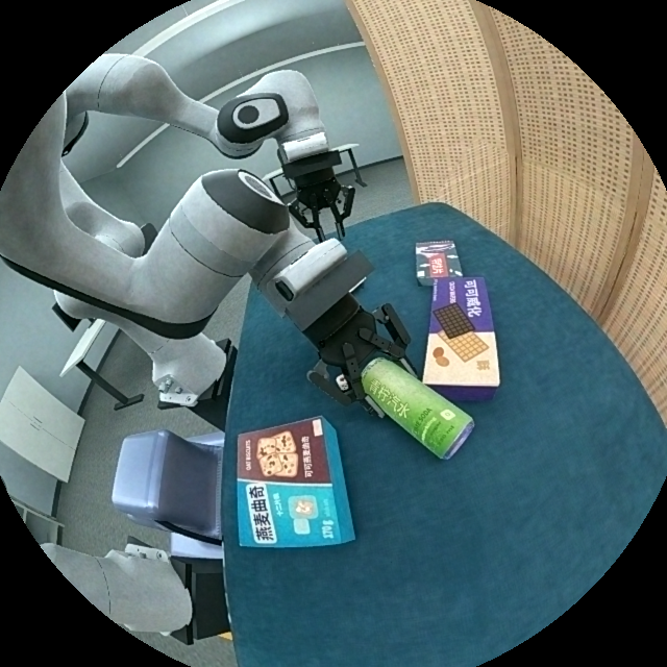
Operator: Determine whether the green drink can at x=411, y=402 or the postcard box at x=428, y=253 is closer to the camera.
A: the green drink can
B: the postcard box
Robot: A
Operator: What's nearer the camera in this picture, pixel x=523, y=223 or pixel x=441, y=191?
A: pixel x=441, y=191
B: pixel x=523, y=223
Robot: B
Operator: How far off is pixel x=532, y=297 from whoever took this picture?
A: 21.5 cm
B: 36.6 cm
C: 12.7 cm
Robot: B
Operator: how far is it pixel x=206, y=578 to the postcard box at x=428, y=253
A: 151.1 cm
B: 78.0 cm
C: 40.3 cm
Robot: B
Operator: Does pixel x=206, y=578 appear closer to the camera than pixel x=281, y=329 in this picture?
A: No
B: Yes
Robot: B
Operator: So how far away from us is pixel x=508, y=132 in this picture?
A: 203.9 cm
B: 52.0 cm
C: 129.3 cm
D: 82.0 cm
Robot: B
